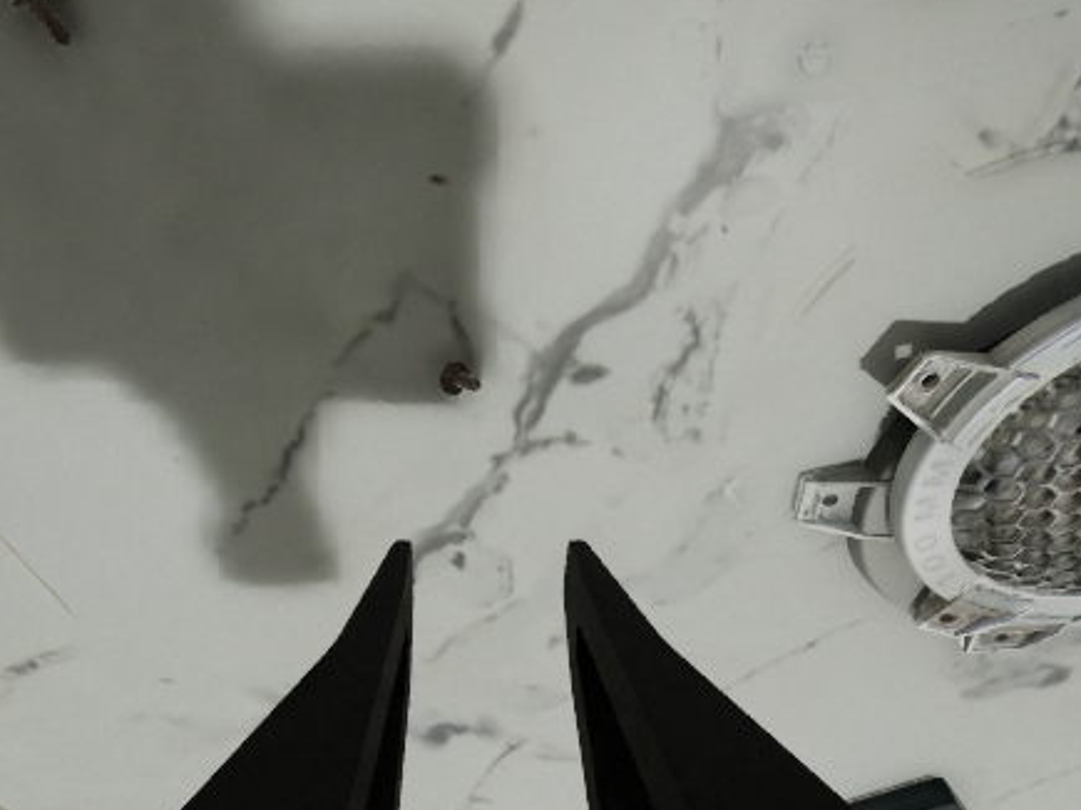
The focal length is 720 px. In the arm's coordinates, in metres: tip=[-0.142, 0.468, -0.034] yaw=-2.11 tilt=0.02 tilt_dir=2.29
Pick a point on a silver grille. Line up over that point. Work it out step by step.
Silver grille: pixel (868, 520)
Going straight down, the gripper lands at: (482, 406)
Error right in the image ≈ 0.102 m
Error up in the image ≈ -0.032 m
Image right, in the arm's axes = (cos(yaw), sin(yaw)) = (cos(-2.11), sin(-2.11)) = (-0.513, -0.858)
Image up, in the arm's axes = (-sin(yaw), cos(yaw)) = (0.858, -0.513)
Move = error right × image right + error up × image up = 0.102 × (-0.513, -0.858) + (-0.032) × (0.858, -0.513) = (-0.080, -0.071) m
Goal = tip + move = (-0.142, 0.468) + (-0.080, -0.071) = (-0.222, 0.397) m
Distance to move = √((-0.080)² + (-0.071)²) = 0.107 m
Lined up before moving (within 0.02 m)? 0.107 ≥ 0.02, so no
